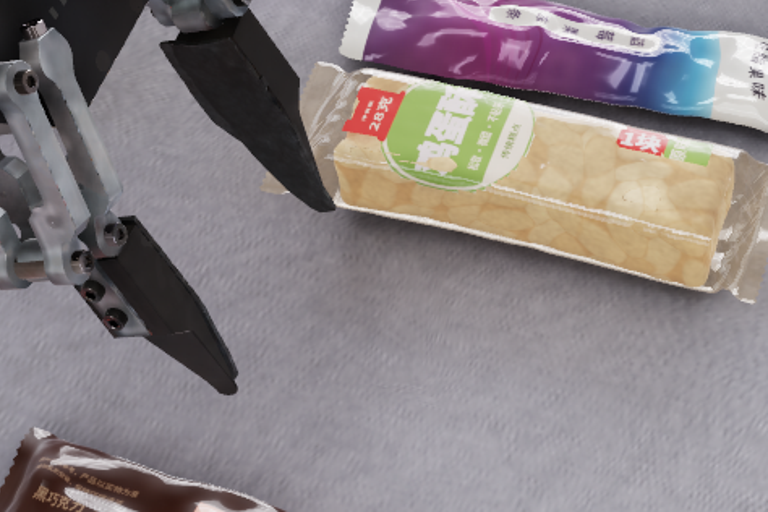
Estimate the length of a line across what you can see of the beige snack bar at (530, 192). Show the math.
Actual size ≈ 4.1 cm
Edges: (518, 244), (550, 107)
Apparent size = √((550 − 518)² + (244 − 107)²) = 141 px
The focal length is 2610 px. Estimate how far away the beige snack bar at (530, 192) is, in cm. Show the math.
Distance from the camera = focal length × actual size ÷ apparent size = 2610 × 4.1 ÷ 141 = 75.9 cm
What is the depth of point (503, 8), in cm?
80.2
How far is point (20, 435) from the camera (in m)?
0.72
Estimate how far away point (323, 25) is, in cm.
82.1
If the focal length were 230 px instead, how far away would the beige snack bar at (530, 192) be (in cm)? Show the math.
Distance from the camera = focal length × actual size ÷ apparent size = 230 × 4.1 ÷ 141 = 6.7 cm
